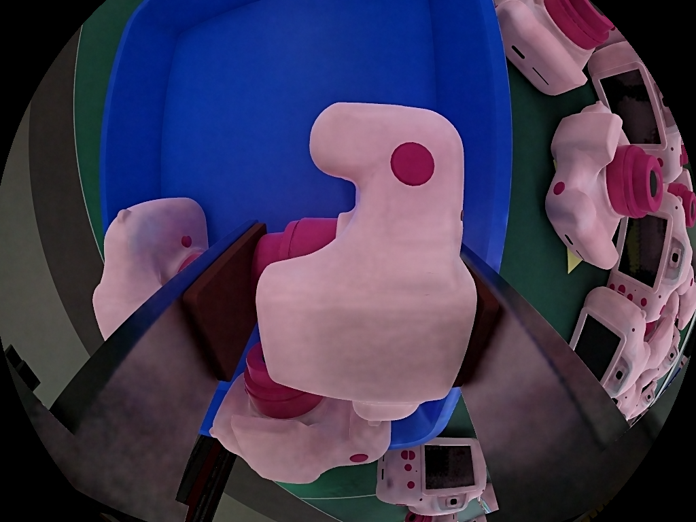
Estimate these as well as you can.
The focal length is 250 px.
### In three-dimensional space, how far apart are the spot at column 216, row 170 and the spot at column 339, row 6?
3.9 inches

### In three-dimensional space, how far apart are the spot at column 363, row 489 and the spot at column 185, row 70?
14.6 inches

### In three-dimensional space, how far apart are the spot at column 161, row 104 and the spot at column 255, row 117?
2.4 inches

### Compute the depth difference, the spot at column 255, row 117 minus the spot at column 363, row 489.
-3.7 inches

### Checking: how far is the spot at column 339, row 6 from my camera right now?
2.7 inches

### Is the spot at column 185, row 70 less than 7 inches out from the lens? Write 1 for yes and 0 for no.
1

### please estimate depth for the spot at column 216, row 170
3.7 inches

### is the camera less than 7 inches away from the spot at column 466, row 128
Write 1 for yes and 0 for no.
1

